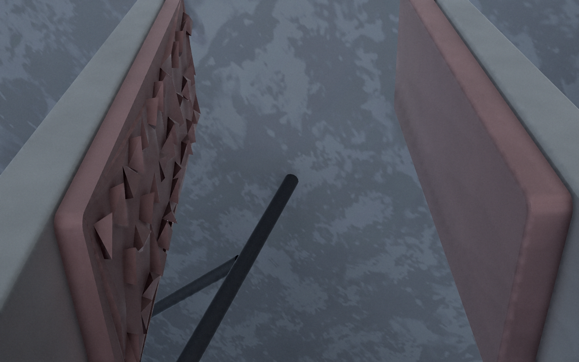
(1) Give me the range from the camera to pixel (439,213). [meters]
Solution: 0.069 meters.
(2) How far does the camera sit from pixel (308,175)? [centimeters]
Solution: The depth is 106.2 centimeters.
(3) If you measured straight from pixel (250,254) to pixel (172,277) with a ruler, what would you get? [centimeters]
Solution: That's roughly 43.6 centimeters.
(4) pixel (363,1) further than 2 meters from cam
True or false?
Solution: False
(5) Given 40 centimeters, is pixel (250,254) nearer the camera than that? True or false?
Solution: False
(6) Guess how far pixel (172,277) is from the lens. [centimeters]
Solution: That's 128.8 centimeters.
